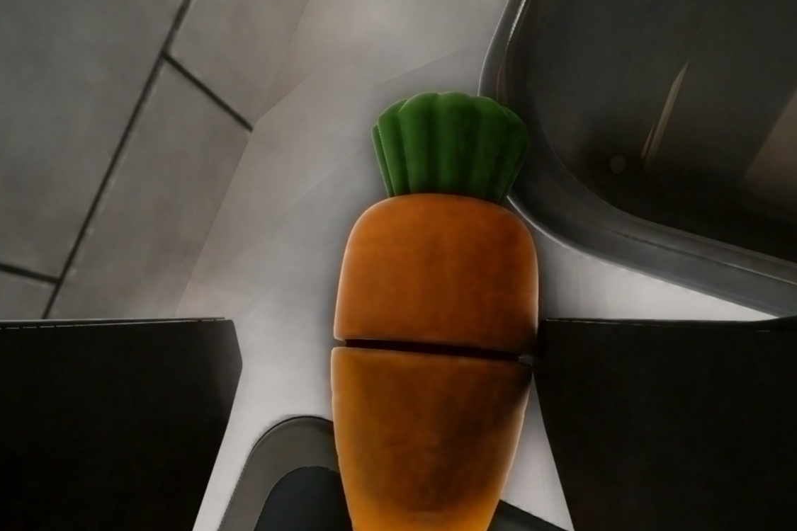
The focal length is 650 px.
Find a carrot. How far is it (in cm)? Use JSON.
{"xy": [421, 512], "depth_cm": 10.3}
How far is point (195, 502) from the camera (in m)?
0.094
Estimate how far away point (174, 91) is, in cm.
13.5
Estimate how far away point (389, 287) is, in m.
0.104
